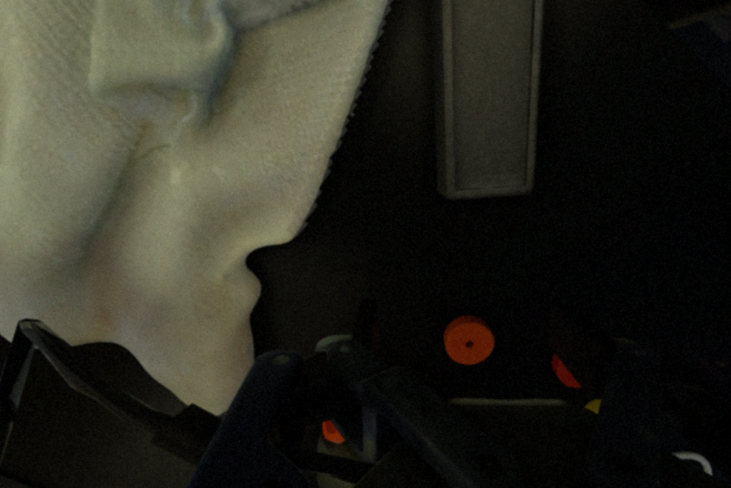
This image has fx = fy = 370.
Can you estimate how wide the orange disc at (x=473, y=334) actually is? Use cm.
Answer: Approximately 3.3 cm
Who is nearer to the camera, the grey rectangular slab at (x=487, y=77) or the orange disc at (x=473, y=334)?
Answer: The grey rectangular slab
